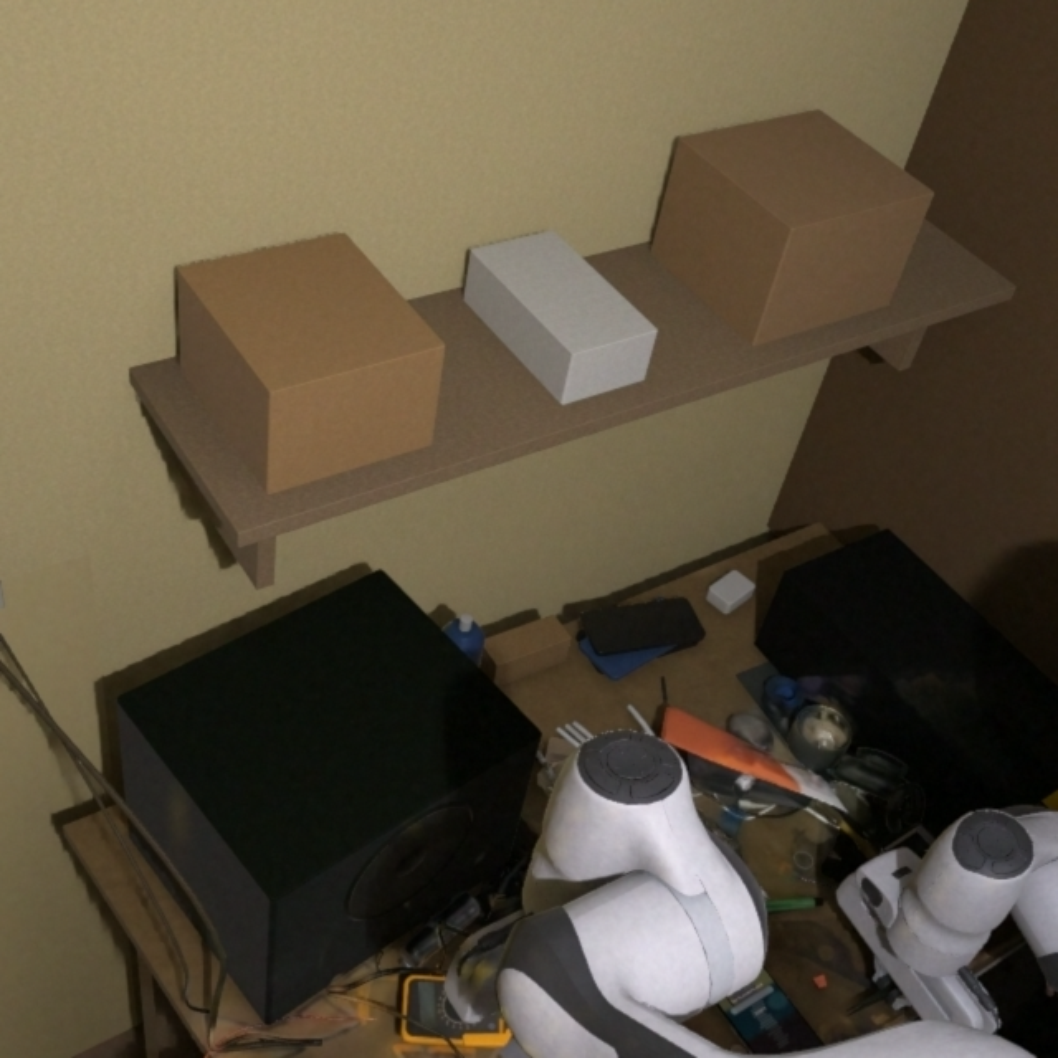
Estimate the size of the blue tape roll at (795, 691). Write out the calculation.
Physical size ≈ 5.0 cm
Edges: (763, 688), (800, 706)
Apparent size = √((800 − 763)² + (706 − 688)²) = 41 px
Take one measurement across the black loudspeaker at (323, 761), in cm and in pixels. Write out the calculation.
Physical size ≈ 35.4 cm
Edges: (240, 636), (428, 918)
Apparent size = √((428 − 240)² + (918 − 636)²) = 339 px
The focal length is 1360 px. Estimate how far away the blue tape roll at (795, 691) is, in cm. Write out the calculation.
Depth = focal length × physical size / apparent size = 1360 × 5.0 / 41 = 165.9 cm
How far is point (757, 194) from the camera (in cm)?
133.0
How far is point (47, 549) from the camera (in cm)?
130.7
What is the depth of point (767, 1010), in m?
1.422
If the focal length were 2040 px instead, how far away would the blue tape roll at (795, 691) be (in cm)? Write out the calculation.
Depth = focal length × physical size / apparent size = 2040 × 5.0 / 41 = 248.8 cm
